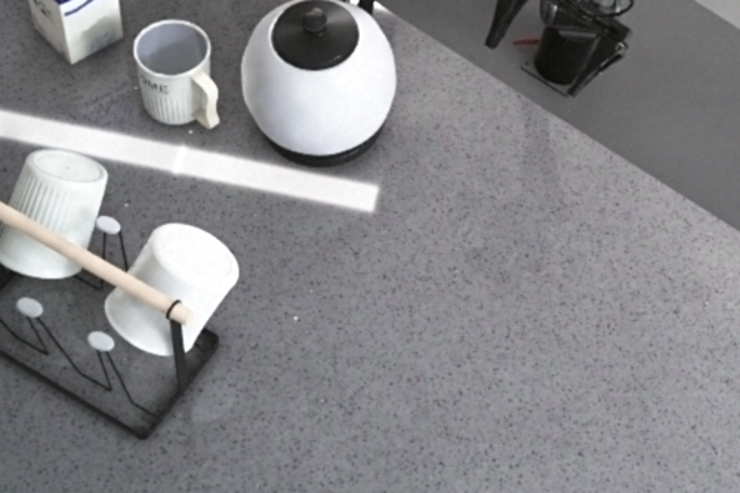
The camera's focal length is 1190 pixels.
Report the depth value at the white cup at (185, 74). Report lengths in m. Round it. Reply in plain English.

Looks like 1.3 metres.

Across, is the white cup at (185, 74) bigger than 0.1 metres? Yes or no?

No

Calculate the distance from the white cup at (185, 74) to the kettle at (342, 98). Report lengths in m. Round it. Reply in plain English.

approx 0.2 metres

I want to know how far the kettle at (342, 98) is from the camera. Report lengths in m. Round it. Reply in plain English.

Roughly 1.3 metres.

